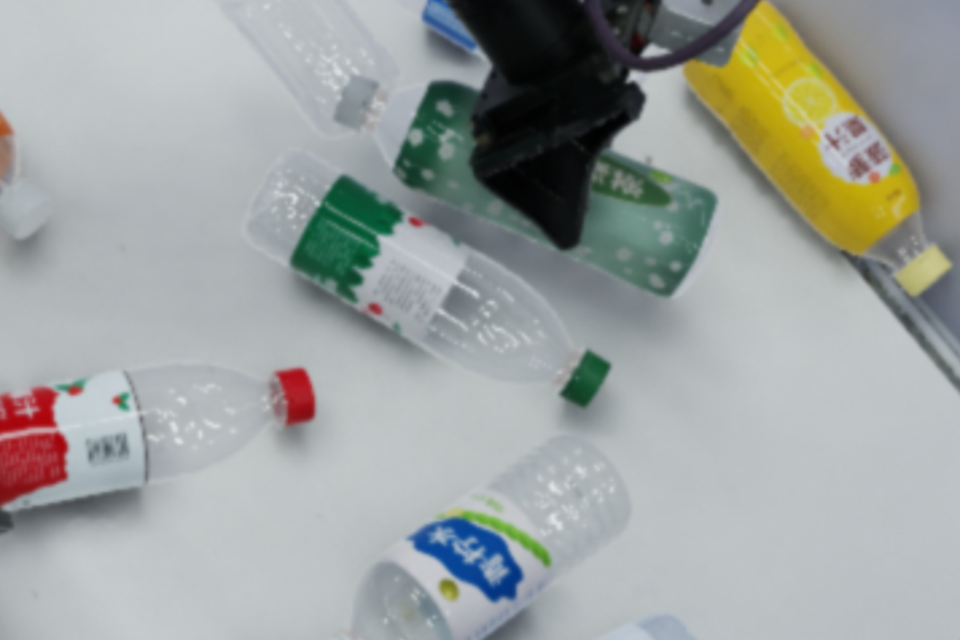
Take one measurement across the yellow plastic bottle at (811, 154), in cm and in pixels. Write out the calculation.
Actual size ≈ 6.7 cm
Edge pixels: (776, 185), (863, 111)
Apparent size = sqrt((863 - 776)^2 + (185 - 111)^2) = 114 px
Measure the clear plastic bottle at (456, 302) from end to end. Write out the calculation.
Actual size ≈ 21.2 cm
Edge pixels: (261, 186), (578, 376)
Apparent size = sqrt((578 - 261)^2 + (376 - 186)^2) = 370 px
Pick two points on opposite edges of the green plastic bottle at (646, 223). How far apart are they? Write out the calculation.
Actual size ≈ 6.6 cm
Edge pixels: (622, 282), (667, 172)
Apparent size = sqrt((667 - 622)^2 + (282 - 172)^2) = 119 px
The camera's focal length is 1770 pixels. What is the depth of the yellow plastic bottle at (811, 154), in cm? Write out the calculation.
Depth = focal length * actual size / apparent size = 1770 * 6.7 / 114 = 104.0 cm
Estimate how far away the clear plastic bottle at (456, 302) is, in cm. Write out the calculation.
Depth = focal length * actual size / apparent size = 1770 * 21.2 / 370 = 101.4 cm
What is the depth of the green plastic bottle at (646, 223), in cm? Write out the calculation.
Depth = focal length * actual size / apparent size = 1770 * 6.6 / 119 = 98.2 cm
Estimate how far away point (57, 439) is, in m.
0.927
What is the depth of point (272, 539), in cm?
99.2
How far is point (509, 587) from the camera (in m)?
0.938
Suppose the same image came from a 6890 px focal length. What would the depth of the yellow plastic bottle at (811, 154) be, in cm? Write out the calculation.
Depth = focal length * actual size / apparent size = 6890 * 6.7 / 114 = 404.9 cm
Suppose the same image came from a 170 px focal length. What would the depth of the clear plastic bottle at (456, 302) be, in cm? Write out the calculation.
Depth = focal length * actual size / apparent size = 170 * 21.2 / 370 = 9.7 cm
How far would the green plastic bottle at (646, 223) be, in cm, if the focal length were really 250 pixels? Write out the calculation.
Depth = focal length * actual size / apparent size = 250 * 6.6 / 119 = 13.9 cm
